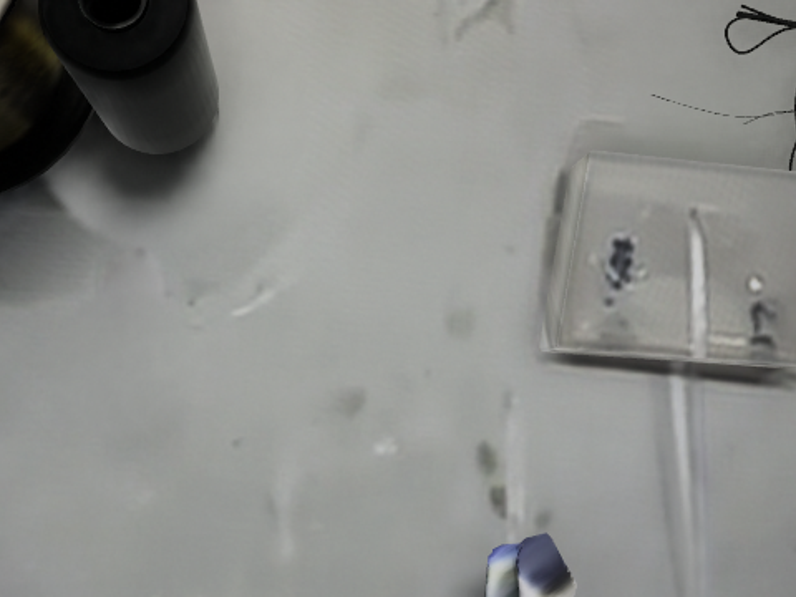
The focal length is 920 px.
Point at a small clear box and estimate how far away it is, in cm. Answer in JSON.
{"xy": [735, 279], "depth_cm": 21.2}
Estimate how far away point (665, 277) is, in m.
0.211
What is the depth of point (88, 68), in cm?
17.0
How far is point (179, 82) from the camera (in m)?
0.184
